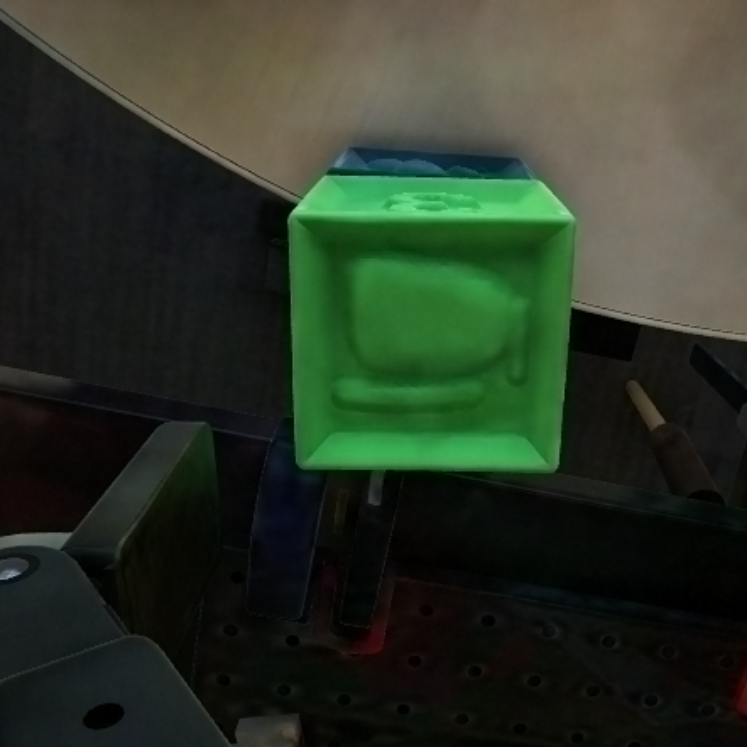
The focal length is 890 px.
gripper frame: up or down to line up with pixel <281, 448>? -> Shift down.
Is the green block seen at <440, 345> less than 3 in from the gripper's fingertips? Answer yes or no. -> Yes.
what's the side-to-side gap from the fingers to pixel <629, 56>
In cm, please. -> I'd say 4.6 cm right.
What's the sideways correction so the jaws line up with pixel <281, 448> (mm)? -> For pixel <281, 448>: 62 mm left.
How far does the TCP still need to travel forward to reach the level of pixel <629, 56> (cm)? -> 15.5 cm ahead.
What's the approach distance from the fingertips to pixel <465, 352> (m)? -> About 0.045 m.
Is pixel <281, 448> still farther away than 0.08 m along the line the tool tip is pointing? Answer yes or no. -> Yes.
